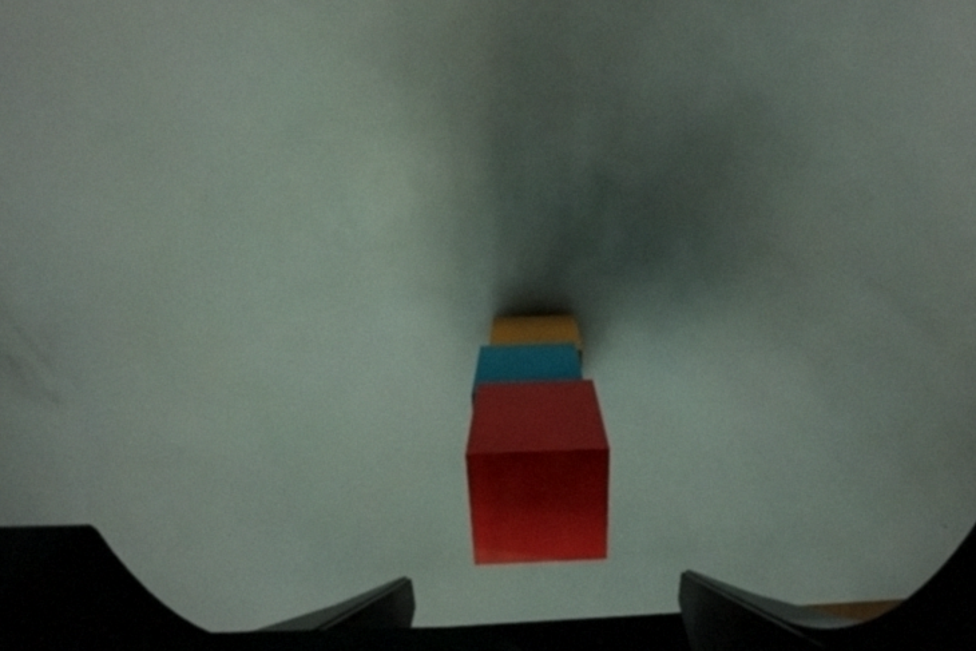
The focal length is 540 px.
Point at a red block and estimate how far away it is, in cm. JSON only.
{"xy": [562, 481], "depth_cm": 15.1}
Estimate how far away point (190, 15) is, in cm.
21.2
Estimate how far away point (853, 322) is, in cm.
27.0
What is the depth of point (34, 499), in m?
0.288
